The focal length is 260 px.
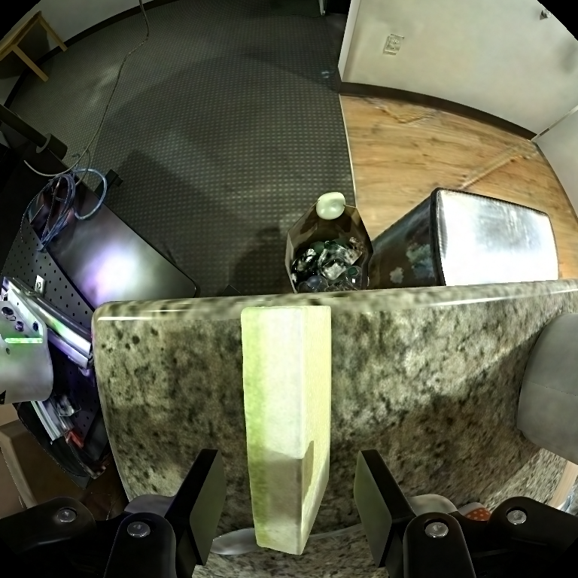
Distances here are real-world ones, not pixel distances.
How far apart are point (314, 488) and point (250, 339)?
0.270 ft

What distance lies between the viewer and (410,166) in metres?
1.163

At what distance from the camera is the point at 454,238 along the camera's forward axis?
0.479 m

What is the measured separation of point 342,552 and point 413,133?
1.643m

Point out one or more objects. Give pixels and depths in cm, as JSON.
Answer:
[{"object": "crumpled packaging", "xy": [330, 272], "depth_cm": 77.6}, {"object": "white rounded blob", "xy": [328, 202], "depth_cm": 74.6}, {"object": "yellow sponge", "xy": [276, 457], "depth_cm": 8.0}]

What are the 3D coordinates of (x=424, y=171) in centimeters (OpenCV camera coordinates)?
(71.1, -61.6, 116.2)

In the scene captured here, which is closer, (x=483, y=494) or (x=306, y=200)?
(x=483, y=494)

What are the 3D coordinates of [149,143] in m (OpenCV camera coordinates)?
(-0.784, -0.818, 1.172)

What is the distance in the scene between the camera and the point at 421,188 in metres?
1.155

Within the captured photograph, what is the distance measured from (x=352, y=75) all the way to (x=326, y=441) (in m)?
1.553

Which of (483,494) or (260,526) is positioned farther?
(483,494)

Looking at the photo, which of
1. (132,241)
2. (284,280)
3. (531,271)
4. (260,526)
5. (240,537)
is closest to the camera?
(260,526)

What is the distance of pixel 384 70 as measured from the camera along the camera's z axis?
3.185ft

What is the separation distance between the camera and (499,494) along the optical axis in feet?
0.460

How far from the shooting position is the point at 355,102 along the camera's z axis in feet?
3.895

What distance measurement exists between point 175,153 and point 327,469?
1.457 metres

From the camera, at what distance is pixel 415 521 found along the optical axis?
0.034 metres

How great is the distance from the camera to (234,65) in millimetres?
1208
